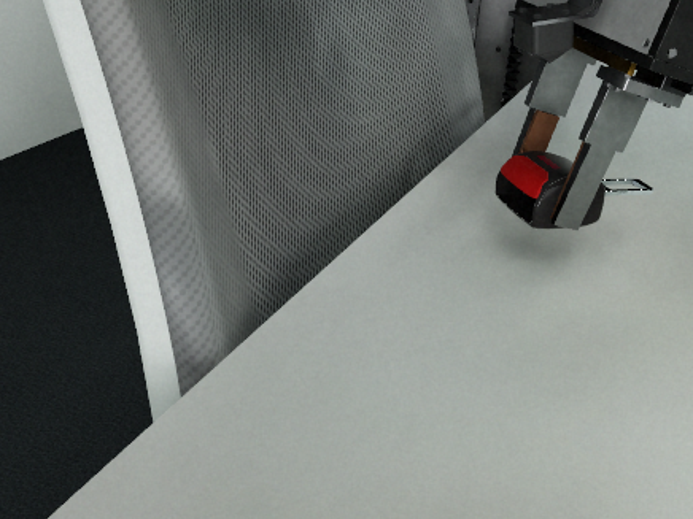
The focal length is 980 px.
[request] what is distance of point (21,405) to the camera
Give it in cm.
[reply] 166.6 cm.
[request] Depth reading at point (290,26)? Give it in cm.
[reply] 59.2 cm.
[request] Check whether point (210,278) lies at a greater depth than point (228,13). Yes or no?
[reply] No.
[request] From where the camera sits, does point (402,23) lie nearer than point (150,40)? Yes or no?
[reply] No.
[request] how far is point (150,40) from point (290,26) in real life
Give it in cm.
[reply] 18.9 cm.
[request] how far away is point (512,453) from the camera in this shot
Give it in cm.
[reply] 37.5 cm.
